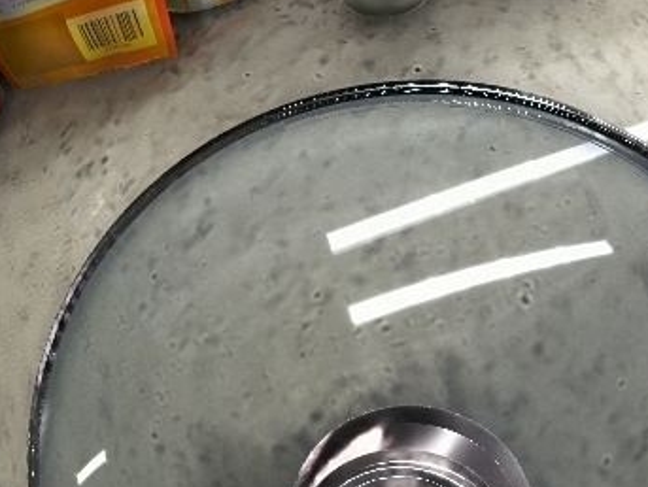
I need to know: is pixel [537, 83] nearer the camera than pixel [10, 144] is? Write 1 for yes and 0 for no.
1
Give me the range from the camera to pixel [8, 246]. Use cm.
17.9
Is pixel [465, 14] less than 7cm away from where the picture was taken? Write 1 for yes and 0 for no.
0
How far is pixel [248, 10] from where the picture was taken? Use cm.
19.6
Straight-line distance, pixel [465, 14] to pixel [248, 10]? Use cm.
9.6
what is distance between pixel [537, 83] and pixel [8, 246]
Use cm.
22.4
